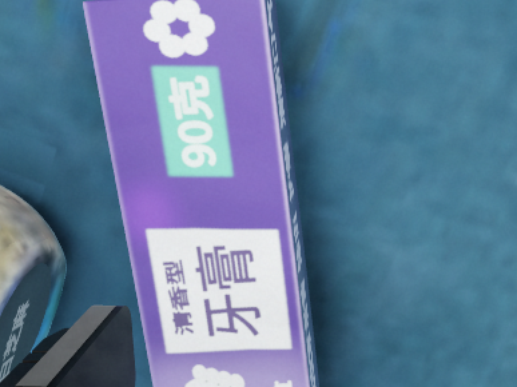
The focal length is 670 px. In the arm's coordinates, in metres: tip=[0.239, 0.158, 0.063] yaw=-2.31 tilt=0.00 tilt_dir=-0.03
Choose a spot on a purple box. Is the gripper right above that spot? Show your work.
Purple box: at (164, 144)
Going straight down, the gripper lands at: (338, 205)
Gap right in the image ≈ -0.058 m
Gap up in the image ≈ 0.030 m
Image right, in the arm's axes = (cos(yaw), sin(yaw)) = (cos(-2.31), sin(-2.31)) = (-0.674, -0.739)
Image up, in the arm's axes = (-sin(yaw), cos(yaw)) = (0.739, -0.674)
Move = gap right × image right + gap up × image up = -0.058 × (-0.674, -0.739) + 0.030 × (0.739, -0.674) = (0.061, 0.023) m
Goal = tip + move = (0.239, 0.158) + (0.061, 0.023) = (0.300, 0.181) m
Distance to move = √(0.061² + 0.023²) = 0.065 m
Lined up (within 0.02 m)? 0.065 ≥ 0.02, so no
